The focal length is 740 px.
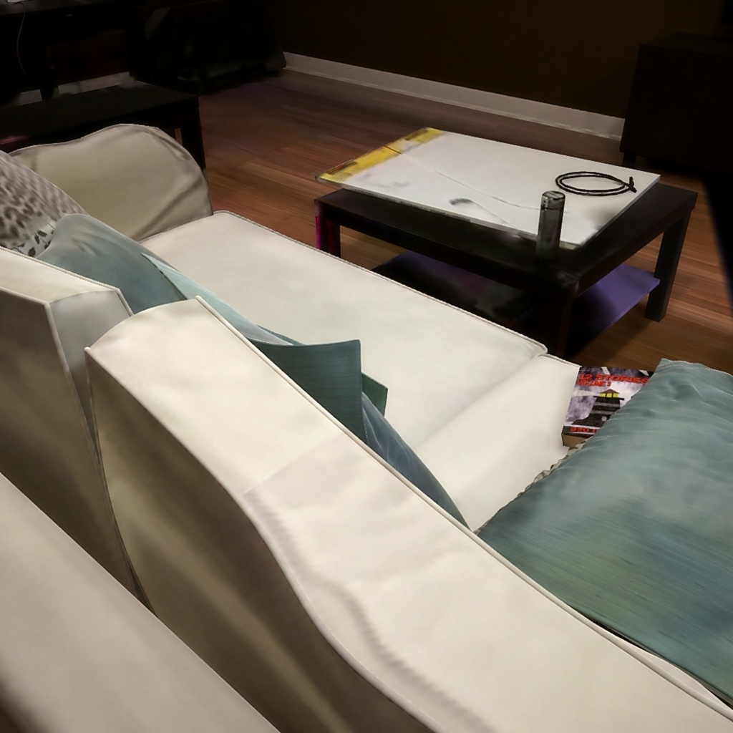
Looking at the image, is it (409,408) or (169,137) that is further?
(169,137)

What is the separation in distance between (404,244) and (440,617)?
1.576 meters

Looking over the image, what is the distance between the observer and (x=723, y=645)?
54.0 centimetres

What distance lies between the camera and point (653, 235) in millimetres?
1966

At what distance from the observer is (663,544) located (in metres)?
0.587

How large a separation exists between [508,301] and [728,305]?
2.701 ft

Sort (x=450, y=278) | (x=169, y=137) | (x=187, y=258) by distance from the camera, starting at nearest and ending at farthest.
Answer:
(x=187, y=258) → (x=169, y=137) → (x=450, y=278)

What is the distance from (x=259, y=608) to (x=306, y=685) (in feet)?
0.188

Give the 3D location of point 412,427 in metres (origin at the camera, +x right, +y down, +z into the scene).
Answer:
(0.071, 0.095, 1.138)

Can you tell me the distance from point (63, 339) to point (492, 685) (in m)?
0.467

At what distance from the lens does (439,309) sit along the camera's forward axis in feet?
4.633

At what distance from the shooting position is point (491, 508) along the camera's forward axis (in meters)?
0.985

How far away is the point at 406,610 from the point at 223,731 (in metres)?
0.119

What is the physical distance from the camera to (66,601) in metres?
0.475

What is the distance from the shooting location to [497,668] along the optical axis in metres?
0.383

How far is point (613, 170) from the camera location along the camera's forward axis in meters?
2.241

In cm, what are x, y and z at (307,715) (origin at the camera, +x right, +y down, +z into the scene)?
(-4.6, 27.1, 57.1)

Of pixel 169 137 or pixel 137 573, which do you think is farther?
pixel 169 137

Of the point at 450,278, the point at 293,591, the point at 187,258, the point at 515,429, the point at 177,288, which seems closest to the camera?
the point at 293,591

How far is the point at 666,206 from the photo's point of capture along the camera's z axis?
2.043 m

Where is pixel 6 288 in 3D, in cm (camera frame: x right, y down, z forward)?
(-32.3, -7.0, 66.2)

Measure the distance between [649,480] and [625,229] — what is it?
142.2 centimetres

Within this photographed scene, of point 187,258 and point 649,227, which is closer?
point 187,258
